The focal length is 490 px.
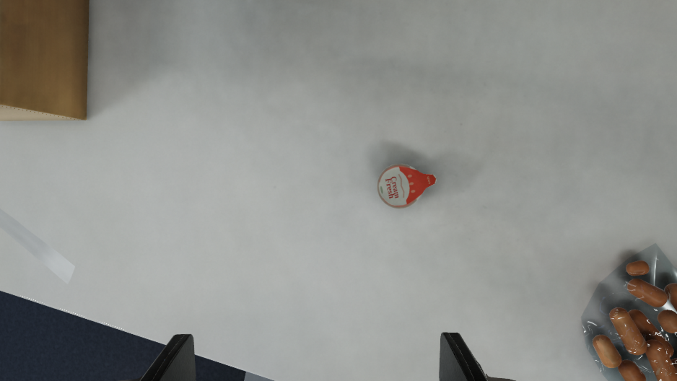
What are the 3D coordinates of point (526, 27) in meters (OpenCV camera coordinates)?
(0.145, -0.126, 0.380)

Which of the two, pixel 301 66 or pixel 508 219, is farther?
pixel 301 66

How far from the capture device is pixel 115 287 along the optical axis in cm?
47.8

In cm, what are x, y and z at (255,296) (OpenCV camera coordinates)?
(-7.6, 9.7, 43.9)

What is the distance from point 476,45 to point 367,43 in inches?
3.49

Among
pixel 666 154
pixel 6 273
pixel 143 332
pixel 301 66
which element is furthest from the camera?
pixel 6 273

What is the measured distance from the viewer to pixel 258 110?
438 mm

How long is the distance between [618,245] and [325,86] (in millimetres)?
261

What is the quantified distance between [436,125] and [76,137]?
14.09 inches

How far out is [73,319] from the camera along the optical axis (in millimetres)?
1545

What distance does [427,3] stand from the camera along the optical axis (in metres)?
0.399

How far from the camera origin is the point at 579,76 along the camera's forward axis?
1.213ft

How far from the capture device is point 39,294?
1.650 ft

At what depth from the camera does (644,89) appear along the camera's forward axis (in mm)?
359

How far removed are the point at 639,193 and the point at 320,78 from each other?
264 mm

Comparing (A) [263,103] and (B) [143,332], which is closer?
(A) [263,103]

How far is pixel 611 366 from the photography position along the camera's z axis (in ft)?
1.145
